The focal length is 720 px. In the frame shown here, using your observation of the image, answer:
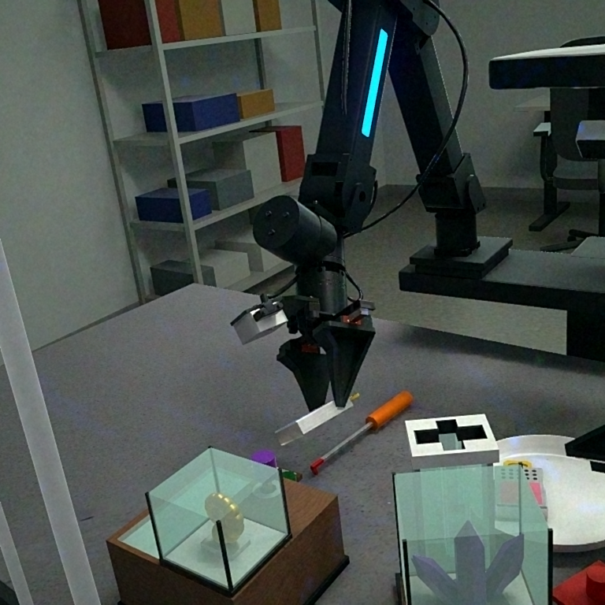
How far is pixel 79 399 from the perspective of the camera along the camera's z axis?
3.622 ft

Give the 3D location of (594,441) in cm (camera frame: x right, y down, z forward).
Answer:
(23.7, 11.3, 58.9)

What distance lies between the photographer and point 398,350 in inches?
44.84

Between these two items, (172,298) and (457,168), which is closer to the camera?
(457,168)

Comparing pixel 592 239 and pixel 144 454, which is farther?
pixel 592 239

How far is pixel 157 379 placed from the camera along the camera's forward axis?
114.0 centimetres

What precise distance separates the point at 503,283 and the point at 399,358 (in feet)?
0.637

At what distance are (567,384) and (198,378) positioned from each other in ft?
1.773

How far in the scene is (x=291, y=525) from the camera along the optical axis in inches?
25.15

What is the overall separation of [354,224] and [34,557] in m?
0.494

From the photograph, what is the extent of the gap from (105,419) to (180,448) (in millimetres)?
159

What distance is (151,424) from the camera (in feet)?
3.295

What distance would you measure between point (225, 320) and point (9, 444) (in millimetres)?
463

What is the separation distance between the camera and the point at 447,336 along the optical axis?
1.165 m

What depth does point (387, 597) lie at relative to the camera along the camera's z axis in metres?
0.655

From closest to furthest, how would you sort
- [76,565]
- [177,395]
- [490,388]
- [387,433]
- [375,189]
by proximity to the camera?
[76,565] → [375,189] → [387,433] → [490,388] → [177,395]

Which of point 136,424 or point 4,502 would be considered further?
point 136,424

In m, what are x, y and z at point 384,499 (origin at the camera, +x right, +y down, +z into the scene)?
(0.090, 0.214, 0.790)

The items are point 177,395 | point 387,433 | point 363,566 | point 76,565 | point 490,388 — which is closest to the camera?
point 76,565

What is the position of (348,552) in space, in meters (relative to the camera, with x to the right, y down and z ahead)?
(0.046, 0.247, 0.716)

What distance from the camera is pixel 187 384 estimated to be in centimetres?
111.0

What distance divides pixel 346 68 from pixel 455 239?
354mm

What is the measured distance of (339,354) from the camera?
744mm
